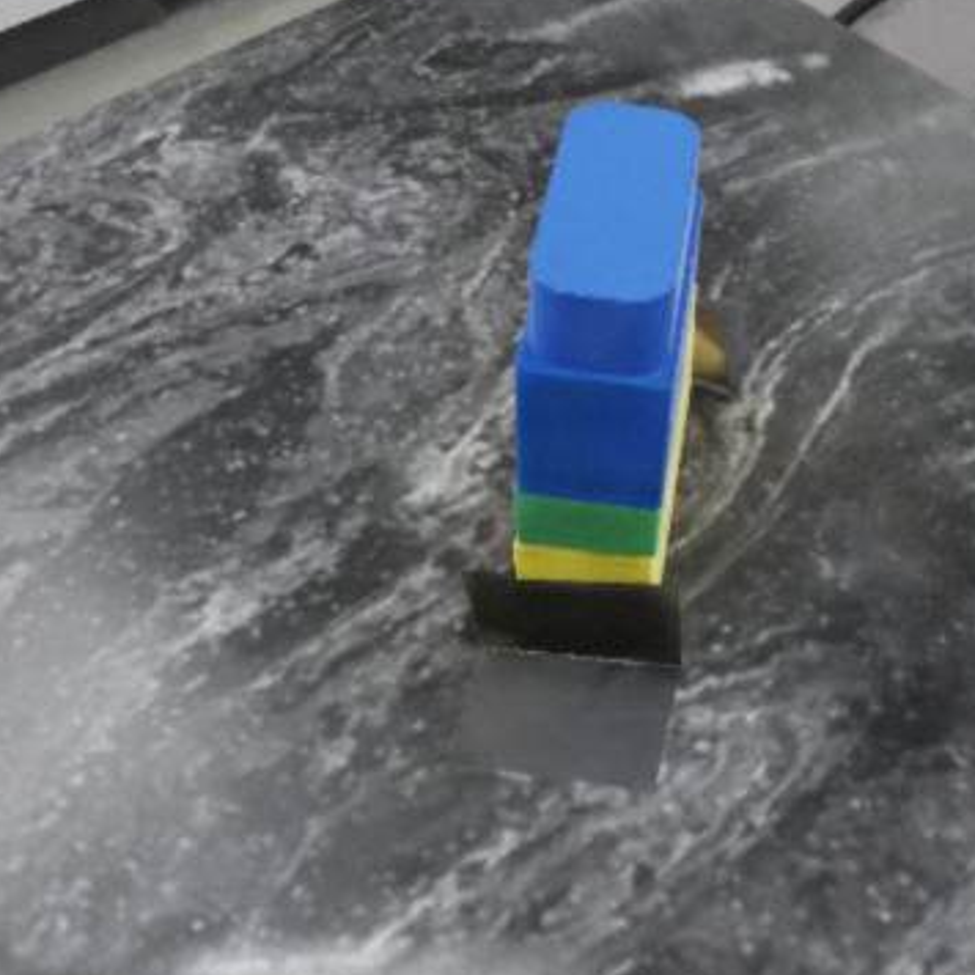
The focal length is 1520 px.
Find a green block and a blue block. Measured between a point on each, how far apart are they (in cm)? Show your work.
Green block: pixel (547, 523), depth ~ 33.2 cm
Blue block: pixel (641, 237), depth ~ 29.3 cm
Gap in the image plane ~ 6.0 cm
Depth gap = 33.2 - 29.3 = 3.9 cm
Total distance = sqrt(gap in the image plane**2 + depth gap**2) = sqrt(6.0**2 + 3.9**2) = 7.2 cm
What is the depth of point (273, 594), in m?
0.38
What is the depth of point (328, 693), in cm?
35.8
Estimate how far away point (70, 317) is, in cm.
43.5
